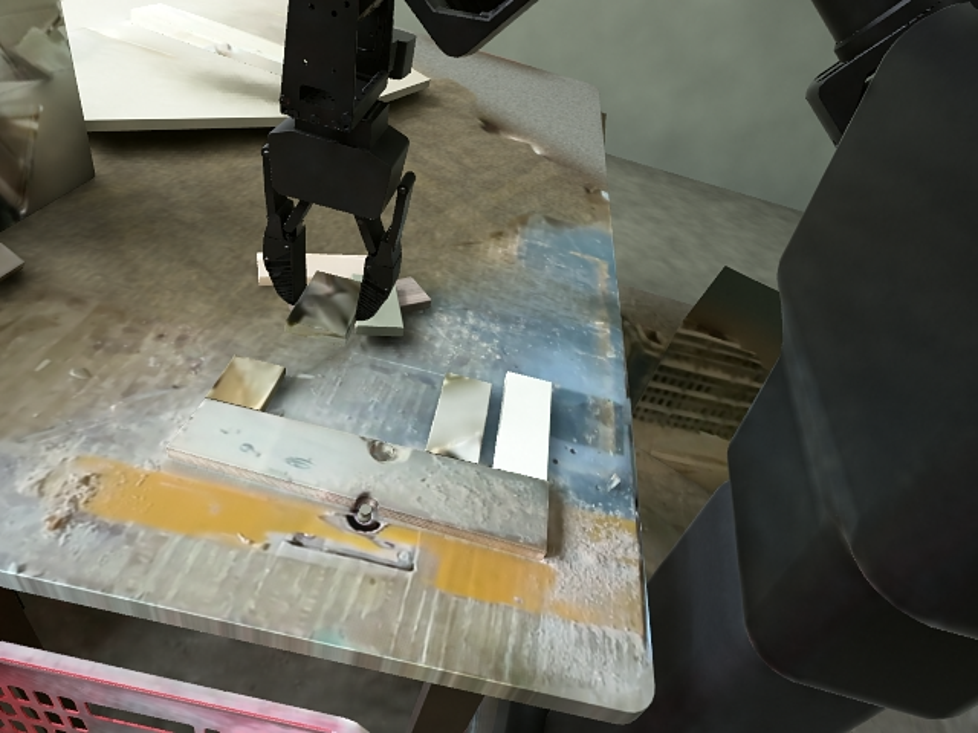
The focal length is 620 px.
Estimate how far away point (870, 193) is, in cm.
36.3
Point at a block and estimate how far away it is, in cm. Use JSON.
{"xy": [327, 316], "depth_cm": 48.4}
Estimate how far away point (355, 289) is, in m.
0.519
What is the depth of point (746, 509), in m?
0.479
